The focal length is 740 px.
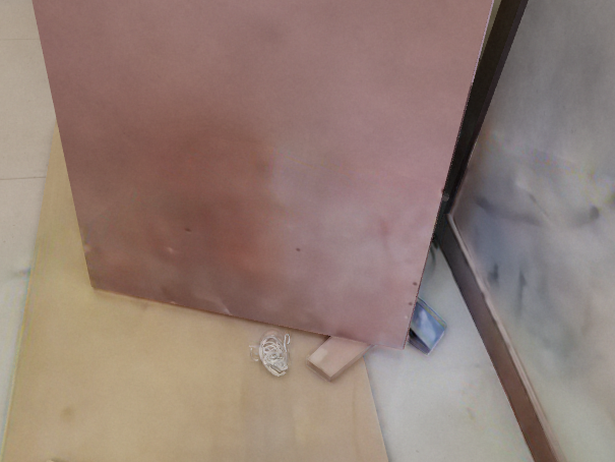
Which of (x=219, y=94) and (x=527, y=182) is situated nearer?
(x=219, y=94)

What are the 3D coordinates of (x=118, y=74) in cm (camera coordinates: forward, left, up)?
(104.5, 26.6, 22.0)

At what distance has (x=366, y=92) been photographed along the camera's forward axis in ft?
3.221

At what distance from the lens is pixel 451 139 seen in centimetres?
100.6

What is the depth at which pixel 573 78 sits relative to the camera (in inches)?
43.98

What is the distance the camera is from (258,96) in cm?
102.1

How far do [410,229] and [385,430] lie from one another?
359 mm

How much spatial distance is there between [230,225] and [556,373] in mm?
573

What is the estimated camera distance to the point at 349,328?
132.0 centimetres

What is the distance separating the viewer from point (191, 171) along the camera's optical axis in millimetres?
1141

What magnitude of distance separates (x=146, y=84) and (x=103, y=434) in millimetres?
563

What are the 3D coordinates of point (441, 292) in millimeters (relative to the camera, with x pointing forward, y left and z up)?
(1480, -268, -123)

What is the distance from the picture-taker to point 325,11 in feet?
3.004

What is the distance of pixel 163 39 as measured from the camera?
99.0cm

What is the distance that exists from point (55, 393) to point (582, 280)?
868 mm

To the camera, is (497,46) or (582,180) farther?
(497,46)

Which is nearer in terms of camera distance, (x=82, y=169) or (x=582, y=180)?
(x=582, y=180)
